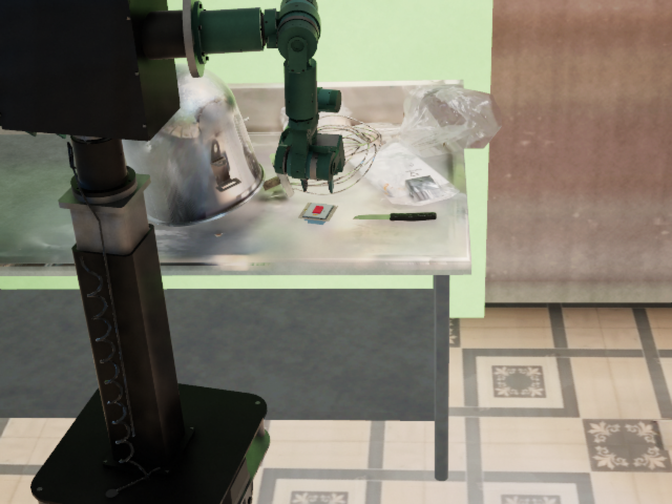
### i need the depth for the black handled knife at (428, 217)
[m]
Approximately 2.84 m.

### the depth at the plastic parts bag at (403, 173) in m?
Close to 3.04 m.

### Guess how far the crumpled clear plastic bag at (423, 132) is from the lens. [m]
Estimated at 3.15 m.

